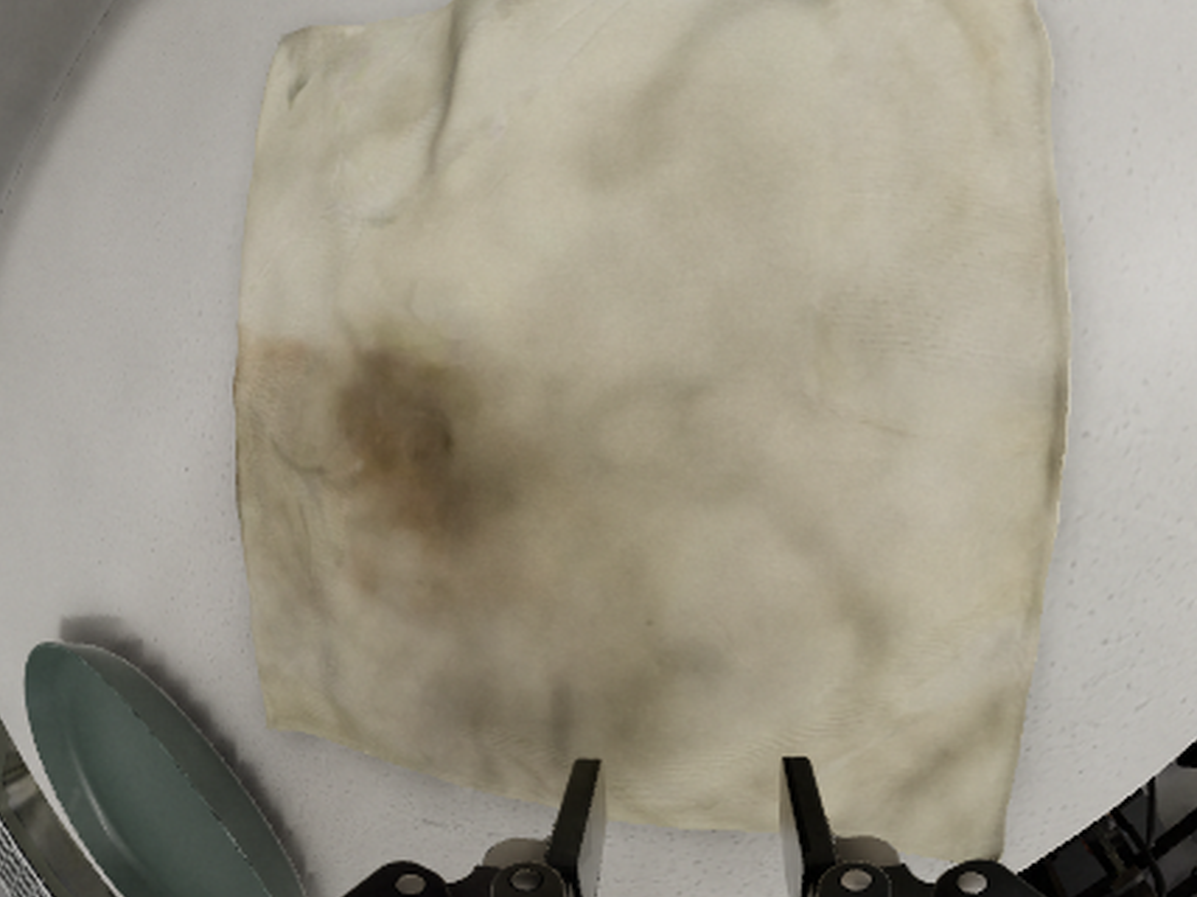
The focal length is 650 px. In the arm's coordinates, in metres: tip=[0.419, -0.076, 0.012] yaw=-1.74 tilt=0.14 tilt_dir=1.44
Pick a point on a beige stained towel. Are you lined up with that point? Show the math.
Beige stained towel: pixel (789, 290)
Spot straight below the gripper: (718, 680)
Gap right in the image ≈ 0.020 m
Gap up in the image ≈ 0.117 m
Image right, in the arm's axes = (cos(yaw), sin(yaw)) = (cos(-1.74), sin(-1.74)) = (-0.168, -0.986)
Image up, in the arm's axes = (-sin(yaw), cos(yaw)) = (0.986, -0.168)
Move = gap right × image right + gap up × image up = 0.020 × (-0.168, -0.986) + 0.117 × (0.986, -0.168) = (0.112, -0.039) m
Goal = tip + move = (0.419, -0.076) + (0.112, -0.039) = (0.531, -0.115) m
Length of the move = √(0.112² + (-0.039)²) = 0.119 m
Lined up (within 0.02 m)? 0.119 ≥ 0.02, so no
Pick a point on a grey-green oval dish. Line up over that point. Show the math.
Grey-green oval dish: pixel (242, 892)
Spot straight below the gripper: (718, 680)
Gap right in the image ≈ -0.271 m
Gap up in the image ≈ -0.203 m
Image right, in the arm's axes = (cos(yaw), sin(yaw)) = (cos(-1.74), sin(-1.74)) = (-0.168, -0.986)
Image up, in the arm's axes = (-sin(yaw), cos(yaw)) = (0.986, -0.168)
Move = gap right × image right + gap up × image up = -0.271 × (-0.168, -0.986) + (-0.203) × (0.986, -0.168) = (-0.155, 0.301) m
Goal = tip + move = (0.419, -0.076) + (-0.155, 0.301) = (0.264, 0.225) m
Length of the move = √((-0.155)² + 0.301²) = 0.339 m
Lined up to begin with (within 0.02 m)? 0.339 ≥ 0.02, so no
